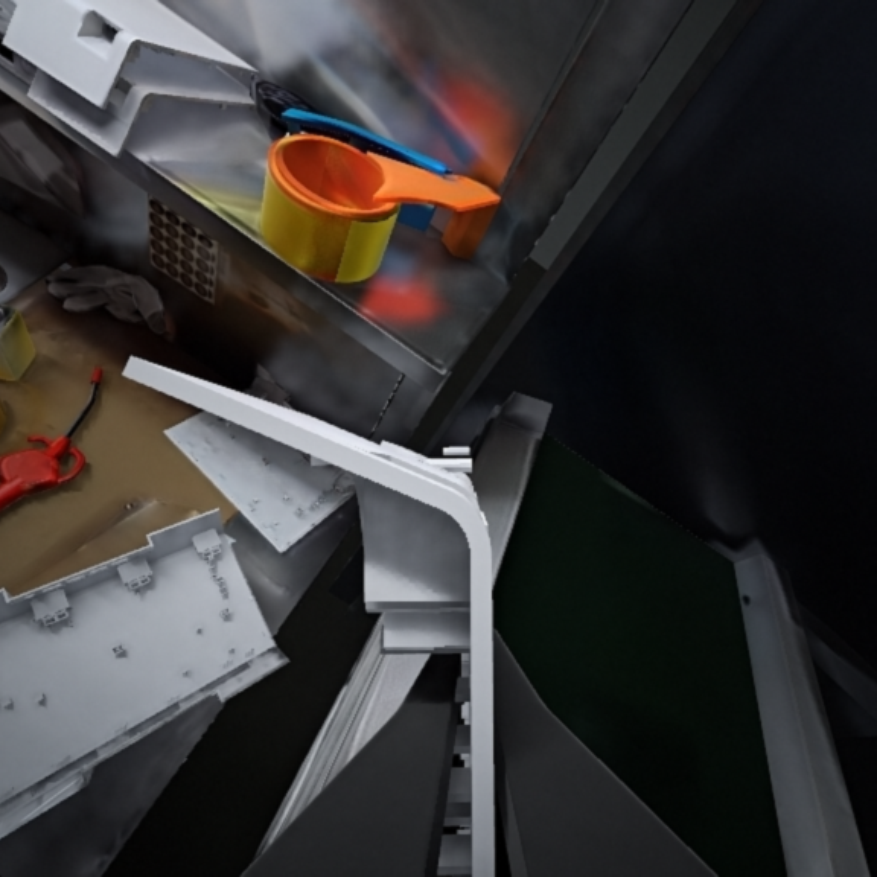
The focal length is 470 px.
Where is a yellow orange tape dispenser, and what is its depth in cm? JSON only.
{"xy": [346, 227], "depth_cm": 30.6}
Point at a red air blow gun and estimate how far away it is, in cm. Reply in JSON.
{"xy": [22, 474], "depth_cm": 51.6}
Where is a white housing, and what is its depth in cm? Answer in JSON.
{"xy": [73, 34], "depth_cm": 28.1}
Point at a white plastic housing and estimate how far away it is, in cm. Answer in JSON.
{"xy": [410, 536], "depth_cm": 6.1}
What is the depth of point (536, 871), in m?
0.040
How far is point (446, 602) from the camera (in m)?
0.063
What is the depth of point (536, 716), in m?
0.064
